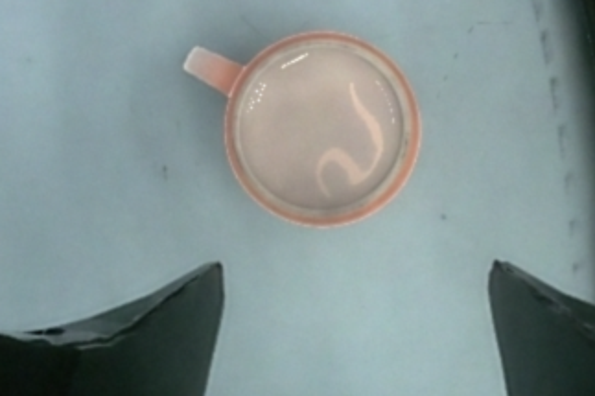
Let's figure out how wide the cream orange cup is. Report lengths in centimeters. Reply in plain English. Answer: Edge to edge, the cream orange cup spans 7.7 cm.
